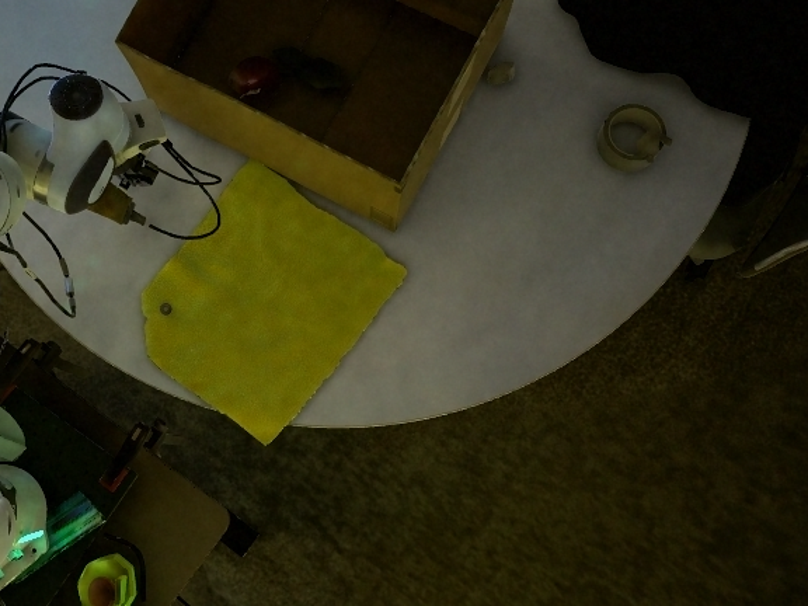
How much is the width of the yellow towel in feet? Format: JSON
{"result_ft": 1.0}

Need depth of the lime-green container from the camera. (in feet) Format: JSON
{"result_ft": 5.0}

